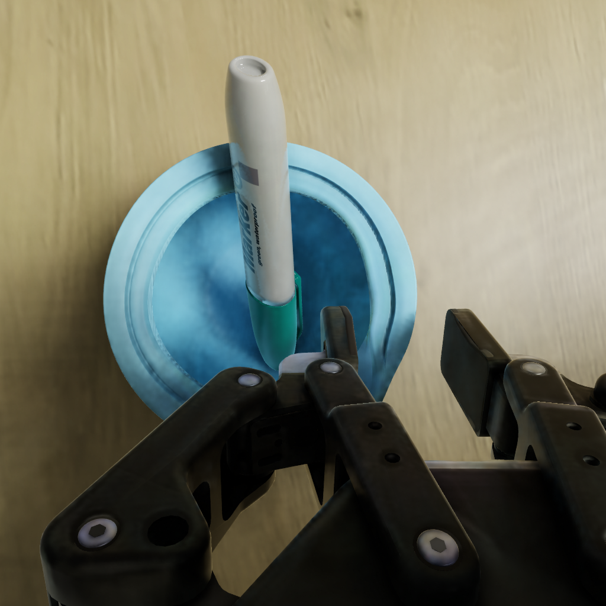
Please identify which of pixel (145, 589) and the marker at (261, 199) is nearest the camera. Pixel (145, 589).
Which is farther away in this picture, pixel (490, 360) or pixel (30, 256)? Pixel (30, 256).
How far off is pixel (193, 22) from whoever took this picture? Approximately 25.3 cm.
